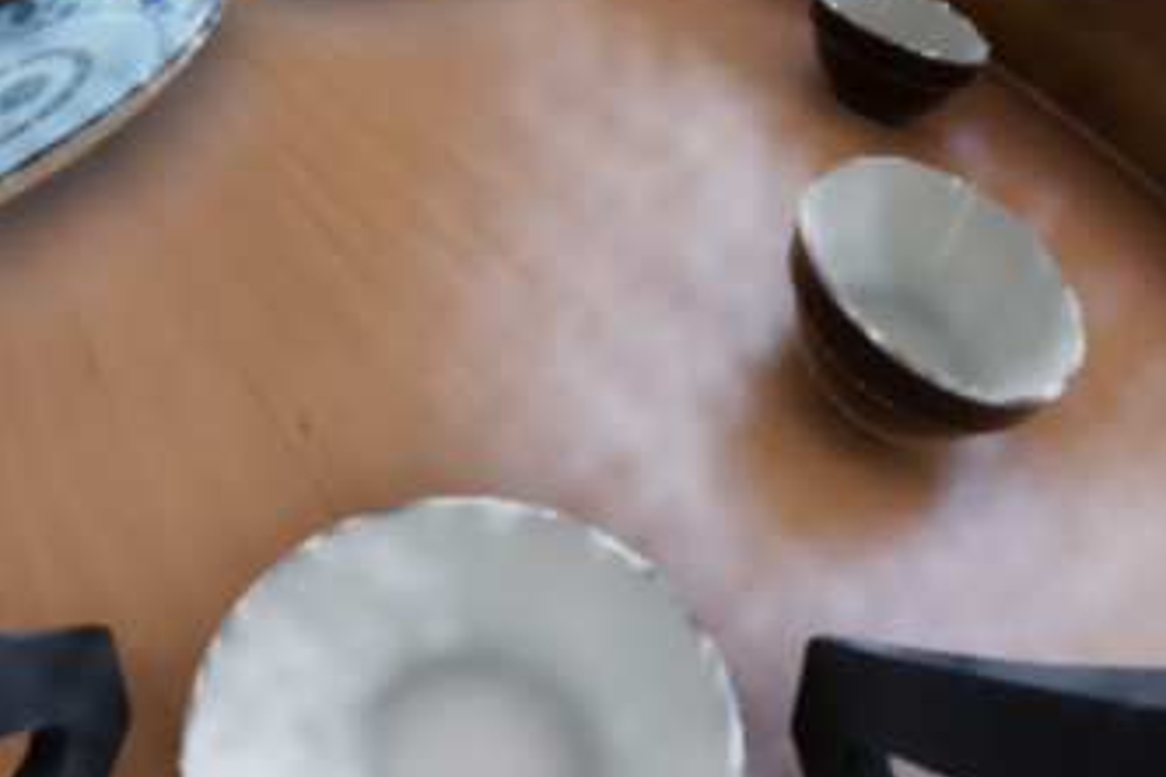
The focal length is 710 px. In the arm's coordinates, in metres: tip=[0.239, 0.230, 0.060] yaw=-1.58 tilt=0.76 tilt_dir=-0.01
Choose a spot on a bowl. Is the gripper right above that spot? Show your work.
Bowl: at (565, 768)
Spot straight below the gripper: (459, 723)
Gap right in the image ≈ 0.015 m
Gap up in the image ≈ -0.007 m
Image right, in the arm's axes = (cos(yaw), sin(yaw)) = (cos(-1.58), sin(-1.58)) = (-0.009, -1.000)
Image up, in the arm's axes = (-sin(yaw), cos(yaw)) = (1.000, -0.009)
Move = gap right × image right + gap up × image up = 0.015 × (-0.009, -1.000) + (-0.007) × (1.000, -0.009) = (-0.007, -0.015) m
Target = tip + move = (0.239, 0.230) + (-0.007, -0.015) = (0.232, 0.215) m
Distance to move = √((-0.007)² + (-0.015)²) = 0.017 m
Lined up (within 0.02 m)? 0.017 < 0.02, so yes
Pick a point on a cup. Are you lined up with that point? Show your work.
Cup: at (985, 334)
Spot straight below the gripper: (459, 723)
Gap right in the image ≈ 0.107 m
Gap up in the image ≈ 0.067 m
Image right, in the arm's axes = (cos(yaw), sin(yaw)) = (cos(-1.58), sin(-1.58)) = (-0.009, -1.000)
Image up, in the arm's axes = (-sin(yaw), cos(yaw)) = (1.000, -0.009)
Move = gap right × image right + gap up × image up = 0.107 × (-0.009, -1.000) + 0.067 × (1.000, -0.009) = (0.066, -0.108) m
Target = tip + move = (0.239, 0.230) + (0.066, -0.108) = (0.305, 0.122) m
Distance to move = √(0.066² + (-0.108)²) = 0.127 m
Lined up (within 0.02 m)? 0.127 ≥ 0.02, so no
